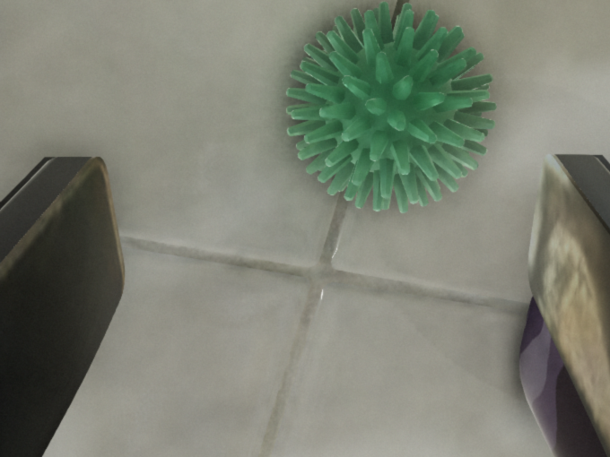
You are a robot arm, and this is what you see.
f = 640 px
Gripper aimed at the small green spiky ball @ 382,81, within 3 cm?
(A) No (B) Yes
B
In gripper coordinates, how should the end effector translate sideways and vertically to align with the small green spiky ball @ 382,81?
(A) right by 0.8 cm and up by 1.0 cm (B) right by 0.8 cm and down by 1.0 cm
A
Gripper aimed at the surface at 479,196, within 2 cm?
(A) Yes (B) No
B
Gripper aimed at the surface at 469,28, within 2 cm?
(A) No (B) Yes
A
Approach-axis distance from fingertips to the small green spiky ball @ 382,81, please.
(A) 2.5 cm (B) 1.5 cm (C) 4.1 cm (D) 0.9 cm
A
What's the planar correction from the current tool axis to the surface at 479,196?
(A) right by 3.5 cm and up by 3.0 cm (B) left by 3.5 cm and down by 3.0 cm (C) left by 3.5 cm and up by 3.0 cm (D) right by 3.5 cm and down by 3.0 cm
D
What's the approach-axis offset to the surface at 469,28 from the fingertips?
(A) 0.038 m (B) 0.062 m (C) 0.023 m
B
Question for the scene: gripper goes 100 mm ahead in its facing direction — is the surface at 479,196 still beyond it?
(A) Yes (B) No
B
